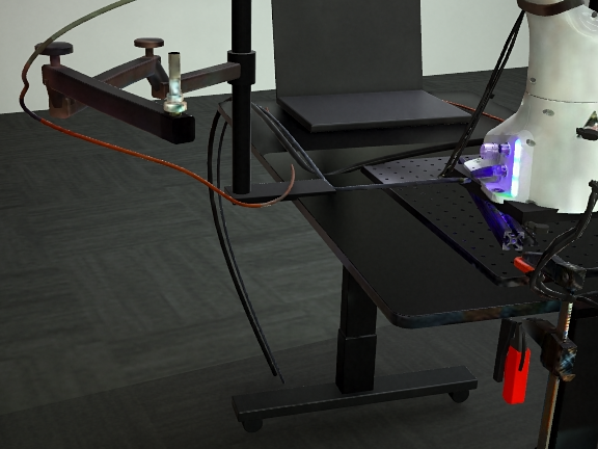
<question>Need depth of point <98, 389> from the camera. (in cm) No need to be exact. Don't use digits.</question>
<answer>Two hundred seventeen centimetres.</answer>
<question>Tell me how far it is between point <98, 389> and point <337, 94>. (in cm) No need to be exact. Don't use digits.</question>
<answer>One hundred centimetres.</answer>
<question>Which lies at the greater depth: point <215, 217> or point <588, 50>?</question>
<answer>Point <215, 217>.</answer>
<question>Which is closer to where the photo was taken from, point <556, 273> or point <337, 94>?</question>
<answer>Point <556, 273>.</answer>
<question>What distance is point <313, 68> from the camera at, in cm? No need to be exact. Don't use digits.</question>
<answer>One hundred eighty-one centimetres.</answer>
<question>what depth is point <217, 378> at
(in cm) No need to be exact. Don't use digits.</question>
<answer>Two hundred twenty-four centimetres.</answer>
